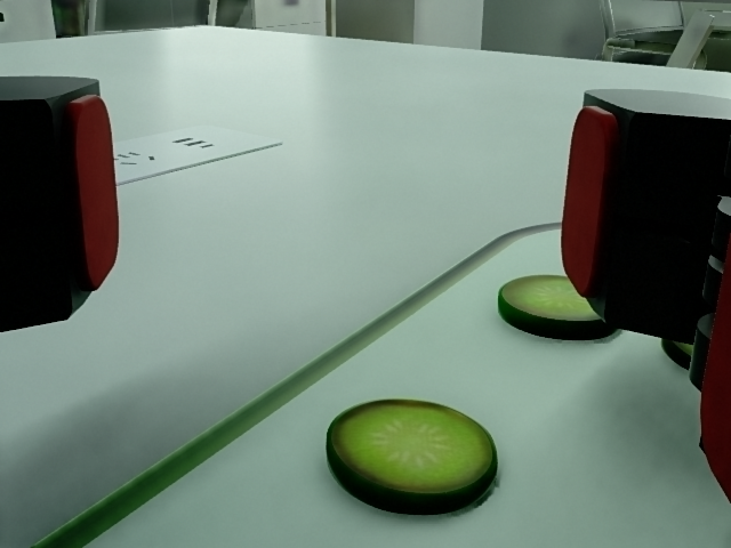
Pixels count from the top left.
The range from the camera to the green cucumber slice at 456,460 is 142 mm.
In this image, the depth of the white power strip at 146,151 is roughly 399 mm.
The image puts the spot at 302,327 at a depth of 215 mm.
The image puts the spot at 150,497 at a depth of 138 mm.
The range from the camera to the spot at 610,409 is 165 mm.
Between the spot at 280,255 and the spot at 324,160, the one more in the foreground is the spot at 280,255.
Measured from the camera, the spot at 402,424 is 152 mm away.
